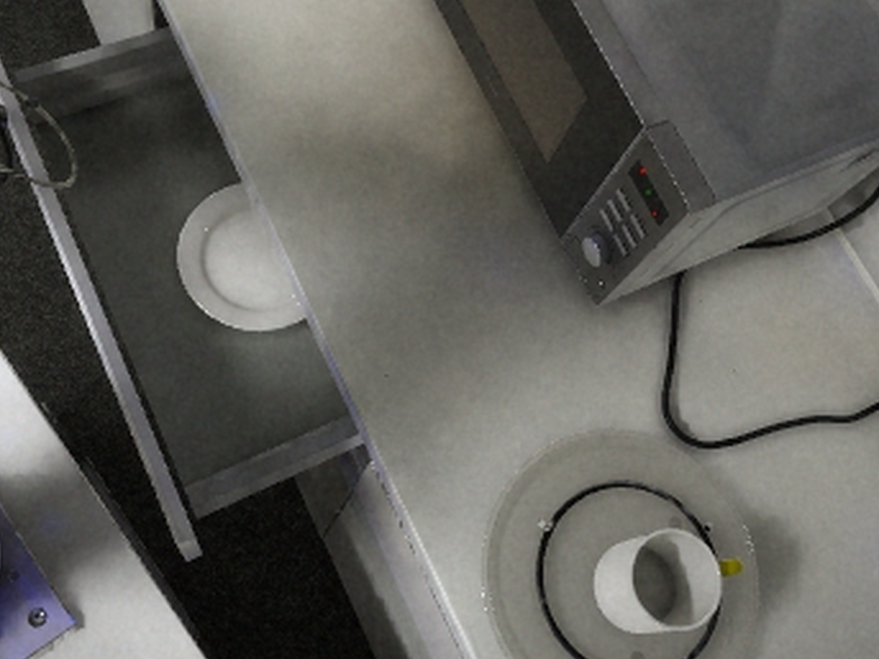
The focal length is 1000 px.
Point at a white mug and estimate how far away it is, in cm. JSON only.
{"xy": [667, 588], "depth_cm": 92.3}
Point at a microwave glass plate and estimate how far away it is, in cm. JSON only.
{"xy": [511, 601], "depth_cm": 90.1}
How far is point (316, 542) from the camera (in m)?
1.767
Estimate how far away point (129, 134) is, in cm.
121.7
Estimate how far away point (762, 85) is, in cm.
84.9
